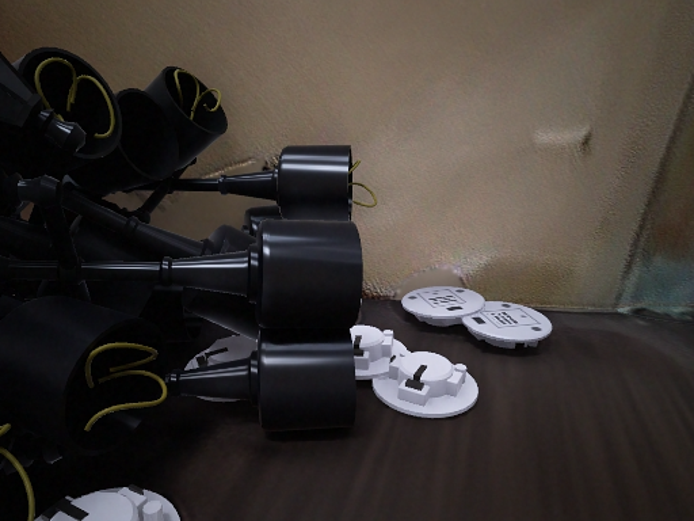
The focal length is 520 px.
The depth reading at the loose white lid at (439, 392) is 7.2 in.
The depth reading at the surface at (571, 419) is 7.0 in.
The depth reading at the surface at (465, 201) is 9.7 in.
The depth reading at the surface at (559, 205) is 9.6 in.
